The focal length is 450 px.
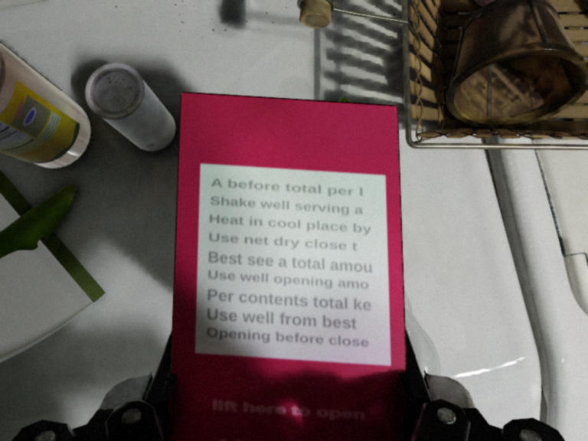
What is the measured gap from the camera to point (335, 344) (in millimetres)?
127

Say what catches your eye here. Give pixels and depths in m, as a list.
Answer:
- brown container (522,66): 0.357 m
- basket (312,19): 0.268 m
- pink box (247,239): 0.131 m
- small white capped container (142,125): 0.334 m

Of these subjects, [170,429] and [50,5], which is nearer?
[170,429]

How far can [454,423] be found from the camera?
0.354 feet

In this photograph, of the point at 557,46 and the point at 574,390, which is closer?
the point at 557,46

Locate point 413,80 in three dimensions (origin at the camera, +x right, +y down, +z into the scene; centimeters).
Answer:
(10.7, -12.6, 40.1)

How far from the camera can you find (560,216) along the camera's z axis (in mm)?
374

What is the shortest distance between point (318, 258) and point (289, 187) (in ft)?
0.07

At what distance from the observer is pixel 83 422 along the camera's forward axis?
0.37 m

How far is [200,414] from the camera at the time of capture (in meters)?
0.12

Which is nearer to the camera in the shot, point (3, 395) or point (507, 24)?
point (507, 24)

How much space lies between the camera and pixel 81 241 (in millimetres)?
389

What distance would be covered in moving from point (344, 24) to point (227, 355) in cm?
36.2

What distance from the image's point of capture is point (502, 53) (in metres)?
0.29

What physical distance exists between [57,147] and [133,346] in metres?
0.17

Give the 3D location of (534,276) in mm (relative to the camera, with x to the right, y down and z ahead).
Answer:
(201, 46, 375)

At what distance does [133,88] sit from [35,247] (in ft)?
0.57

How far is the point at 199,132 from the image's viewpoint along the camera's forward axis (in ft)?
0.44
